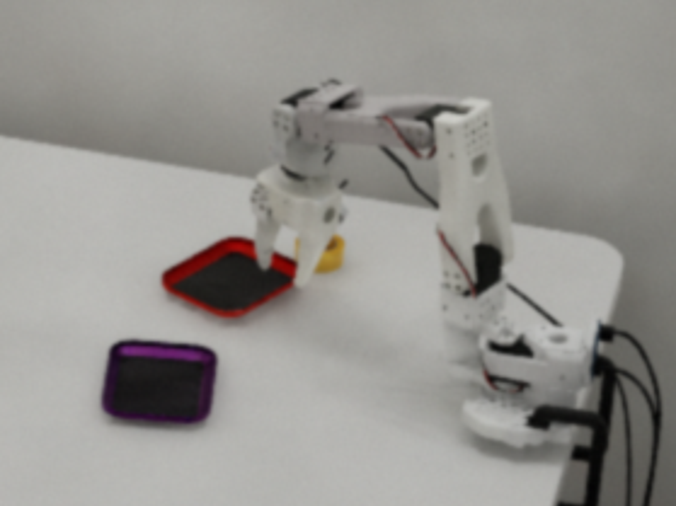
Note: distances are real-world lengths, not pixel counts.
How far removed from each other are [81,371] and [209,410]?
0.123 meters

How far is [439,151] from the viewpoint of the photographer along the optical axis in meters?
2.535

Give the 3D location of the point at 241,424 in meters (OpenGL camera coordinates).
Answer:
(-0.077, -0.136, -2.611)

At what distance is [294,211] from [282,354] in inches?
4.85

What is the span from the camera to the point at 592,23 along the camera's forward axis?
2.848m

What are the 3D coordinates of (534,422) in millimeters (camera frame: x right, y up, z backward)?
(153, -132, -2582)

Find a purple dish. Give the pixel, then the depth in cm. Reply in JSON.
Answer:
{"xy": [175, 374], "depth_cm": 266.2}

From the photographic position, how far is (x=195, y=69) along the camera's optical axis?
2.960 metres

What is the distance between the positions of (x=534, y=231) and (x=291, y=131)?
0.353 metres

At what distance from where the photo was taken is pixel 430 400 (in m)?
2.659

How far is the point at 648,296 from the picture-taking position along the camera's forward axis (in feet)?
9.746

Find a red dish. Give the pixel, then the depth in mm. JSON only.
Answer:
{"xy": [219, 272], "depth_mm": 2801}

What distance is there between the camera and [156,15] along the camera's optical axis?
9.653 feet

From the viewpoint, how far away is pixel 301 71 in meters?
2.937

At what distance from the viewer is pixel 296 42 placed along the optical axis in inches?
115.09
